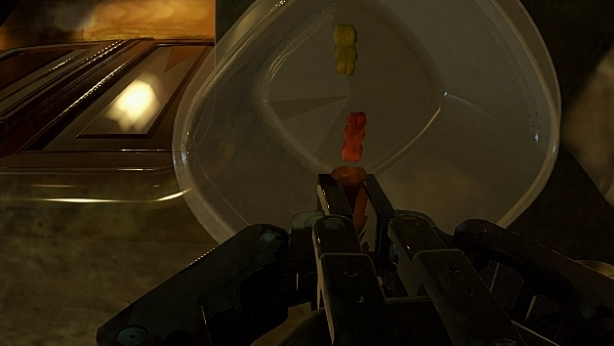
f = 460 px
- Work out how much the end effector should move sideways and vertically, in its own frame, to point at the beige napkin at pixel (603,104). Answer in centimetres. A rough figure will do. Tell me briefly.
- Move the gripper 21cm right and 2cm up.
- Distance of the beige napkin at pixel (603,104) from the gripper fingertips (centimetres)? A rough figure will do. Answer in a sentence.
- Distance from the claw tips to the beige napkin at pixel (603,104) is estimated at 24cm.
